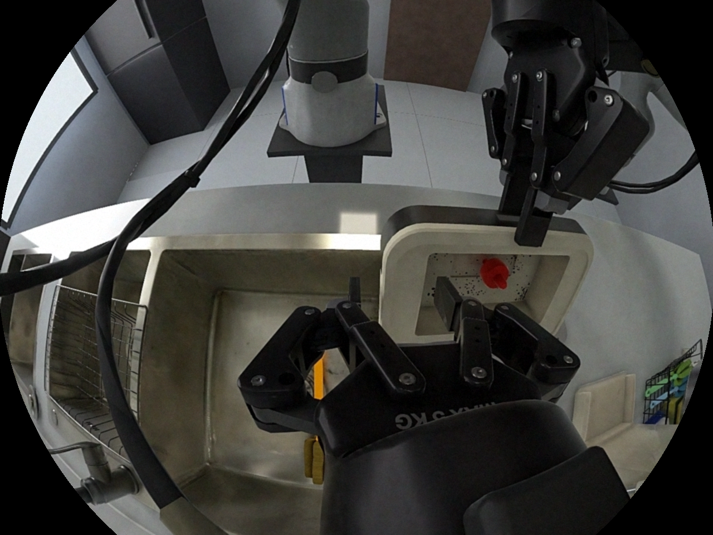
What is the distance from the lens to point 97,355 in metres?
0.343

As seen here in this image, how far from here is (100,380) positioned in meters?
0.332

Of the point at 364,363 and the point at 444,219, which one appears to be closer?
the point at 364,363

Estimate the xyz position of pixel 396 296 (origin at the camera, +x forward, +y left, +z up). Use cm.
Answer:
(15.9, -2.6, -1.9)

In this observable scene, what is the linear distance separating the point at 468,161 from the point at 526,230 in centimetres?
167.0

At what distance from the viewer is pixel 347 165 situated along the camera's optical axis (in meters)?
0.461

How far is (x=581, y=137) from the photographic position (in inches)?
2.54

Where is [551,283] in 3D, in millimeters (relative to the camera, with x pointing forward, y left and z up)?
(168, -170, -14)

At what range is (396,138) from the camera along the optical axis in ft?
5.036

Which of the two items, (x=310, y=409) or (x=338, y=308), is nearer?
(x=310, y=409)

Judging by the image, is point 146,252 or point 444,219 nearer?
point 444,219

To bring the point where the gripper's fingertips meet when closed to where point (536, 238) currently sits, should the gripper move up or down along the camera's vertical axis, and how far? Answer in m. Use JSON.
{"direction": "up", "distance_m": 0.032}

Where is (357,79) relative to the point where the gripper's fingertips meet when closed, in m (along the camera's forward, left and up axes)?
(0.097, 0.028, 0.269)

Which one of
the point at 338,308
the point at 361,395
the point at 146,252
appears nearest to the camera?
the point at 361,395

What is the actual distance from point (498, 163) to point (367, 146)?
1646 millimetres

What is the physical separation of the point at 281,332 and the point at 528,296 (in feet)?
0.742

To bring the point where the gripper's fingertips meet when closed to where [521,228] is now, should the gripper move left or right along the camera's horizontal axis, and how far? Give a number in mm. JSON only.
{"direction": "right", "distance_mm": 70}

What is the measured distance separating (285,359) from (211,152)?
0.103 metres

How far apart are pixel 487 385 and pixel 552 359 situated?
0.042 metres

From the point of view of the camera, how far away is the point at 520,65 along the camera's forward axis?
9.2 cm

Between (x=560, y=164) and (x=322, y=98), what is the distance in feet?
0.996

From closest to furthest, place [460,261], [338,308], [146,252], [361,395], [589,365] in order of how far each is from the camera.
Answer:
[361,395]
[338,308]
[460,261]
[589,365]
[146,252]

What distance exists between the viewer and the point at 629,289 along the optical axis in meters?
0.274

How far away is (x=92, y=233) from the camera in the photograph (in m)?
0.300

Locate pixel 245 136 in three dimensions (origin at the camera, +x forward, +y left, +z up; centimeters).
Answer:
(155.4, 83.8, 98.9)

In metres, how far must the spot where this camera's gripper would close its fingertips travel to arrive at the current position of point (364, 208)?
0.168

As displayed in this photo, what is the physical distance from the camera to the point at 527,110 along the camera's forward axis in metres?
0.100
